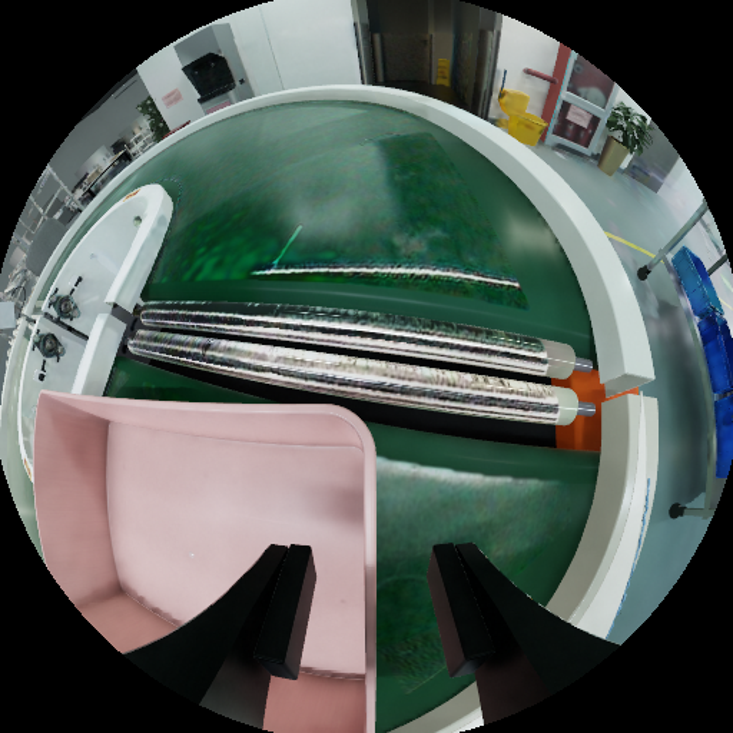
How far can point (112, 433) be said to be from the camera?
180 mm

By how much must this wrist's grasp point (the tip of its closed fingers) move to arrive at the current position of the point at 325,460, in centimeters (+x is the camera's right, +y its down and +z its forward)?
(-2.9, -0.6, 8.1)

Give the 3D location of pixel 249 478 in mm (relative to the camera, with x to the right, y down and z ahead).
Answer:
(-83, 80, 160)

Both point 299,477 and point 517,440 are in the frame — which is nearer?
point 299,477

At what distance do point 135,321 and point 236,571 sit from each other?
1.045 ft

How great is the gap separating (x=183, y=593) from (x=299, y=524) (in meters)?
0.15

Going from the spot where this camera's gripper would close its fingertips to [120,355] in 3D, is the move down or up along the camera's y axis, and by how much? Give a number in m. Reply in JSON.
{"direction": "up", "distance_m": 0.081}

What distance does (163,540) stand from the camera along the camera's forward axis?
5.66 inches

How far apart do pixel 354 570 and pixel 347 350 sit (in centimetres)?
19.5

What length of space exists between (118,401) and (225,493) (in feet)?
0.35

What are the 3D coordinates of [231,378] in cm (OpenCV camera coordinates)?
(-14.9, 1.3, 26.0)

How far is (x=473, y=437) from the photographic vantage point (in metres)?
0.22

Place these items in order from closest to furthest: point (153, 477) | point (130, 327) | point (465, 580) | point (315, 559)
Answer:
1. point (465, 580)
2. point (315, 559)
3. point (153, 477)
4. point (130, 327)

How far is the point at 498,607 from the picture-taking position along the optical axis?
3.7 cm

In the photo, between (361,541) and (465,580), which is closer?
(465,580)

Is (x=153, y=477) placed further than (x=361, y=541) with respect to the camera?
Yes

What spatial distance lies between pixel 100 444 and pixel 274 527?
226 millimetres

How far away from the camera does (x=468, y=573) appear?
0.06 metres

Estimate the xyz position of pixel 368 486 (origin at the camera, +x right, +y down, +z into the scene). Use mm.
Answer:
(1, 33, 67)

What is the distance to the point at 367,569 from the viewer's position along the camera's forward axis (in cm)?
5.9

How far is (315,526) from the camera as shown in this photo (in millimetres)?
147

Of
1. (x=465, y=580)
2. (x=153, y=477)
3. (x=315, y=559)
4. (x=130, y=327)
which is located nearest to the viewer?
(x=465, y=580)

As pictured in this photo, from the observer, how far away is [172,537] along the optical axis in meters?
0.14

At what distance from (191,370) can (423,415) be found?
272 millimetres

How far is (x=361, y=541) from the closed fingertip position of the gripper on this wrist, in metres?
0.08

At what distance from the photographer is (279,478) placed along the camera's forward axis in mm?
159

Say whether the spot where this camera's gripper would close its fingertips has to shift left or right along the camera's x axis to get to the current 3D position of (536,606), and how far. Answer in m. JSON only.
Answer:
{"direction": "right", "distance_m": 0.039}
